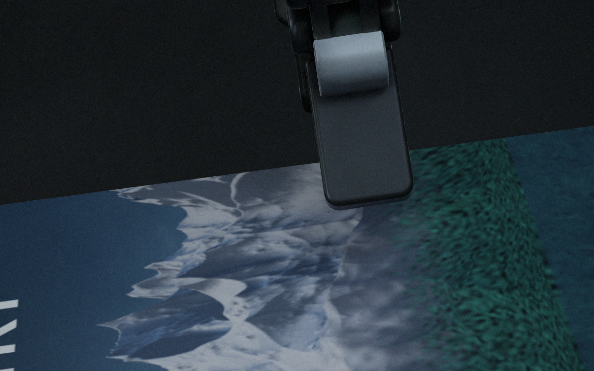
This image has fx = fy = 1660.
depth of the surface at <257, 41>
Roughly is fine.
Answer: ~66 cm.
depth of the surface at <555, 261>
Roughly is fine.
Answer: ~41 cm.
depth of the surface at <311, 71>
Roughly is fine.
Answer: ~41 cm.
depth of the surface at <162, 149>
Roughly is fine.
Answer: ~63 cm.
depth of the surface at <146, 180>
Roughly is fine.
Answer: ~62 cm.
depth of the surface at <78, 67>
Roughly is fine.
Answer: ~66 cm.
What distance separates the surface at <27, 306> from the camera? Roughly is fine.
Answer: ~42 cm.
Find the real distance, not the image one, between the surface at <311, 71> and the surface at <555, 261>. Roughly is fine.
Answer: ~8 cm.
